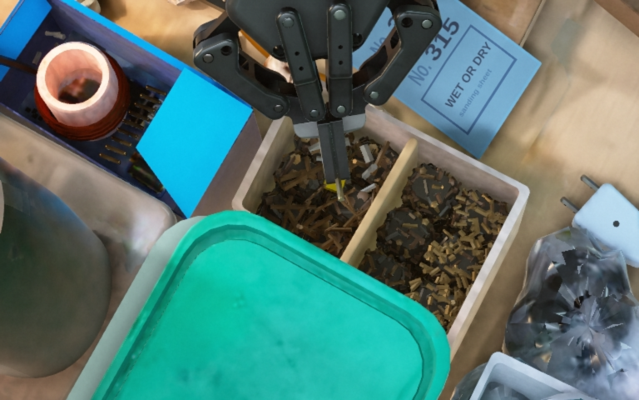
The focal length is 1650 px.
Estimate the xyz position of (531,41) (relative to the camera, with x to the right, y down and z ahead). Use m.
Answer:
(0.129, -0.096, 1.006)

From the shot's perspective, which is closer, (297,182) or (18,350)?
(18,350)

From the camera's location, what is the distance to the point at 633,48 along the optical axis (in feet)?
3.287

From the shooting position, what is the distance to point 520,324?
36.63 inches

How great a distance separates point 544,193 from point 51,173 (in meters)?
0.295

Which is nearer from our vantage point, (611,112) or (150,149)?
(150,149)

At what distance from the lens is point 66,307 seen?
78.4 cm

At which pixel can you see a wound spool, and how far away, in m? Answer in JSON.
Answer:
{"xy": [90, 102], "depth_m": 0.905}

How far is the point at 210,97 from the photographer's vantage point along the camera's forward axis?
0.896 metres

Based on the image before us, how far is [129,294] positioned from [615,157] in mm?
348

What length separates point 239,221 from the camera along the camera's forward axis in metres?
0.768

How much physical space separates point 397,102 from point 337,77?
0.560 ft

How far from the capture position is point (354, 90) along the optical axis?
0.849 meters

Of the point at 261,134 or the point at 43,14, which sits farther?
the point at 261,134

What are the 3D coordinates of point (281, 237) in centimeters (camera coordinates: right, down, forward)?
(-1.7, 1.7, 76.5)

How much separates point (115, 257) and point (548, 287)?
24.5 centimetres

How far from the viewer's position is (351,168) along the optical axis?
0.936 meters

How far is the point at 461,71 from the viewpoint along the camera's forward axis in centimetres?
98.5
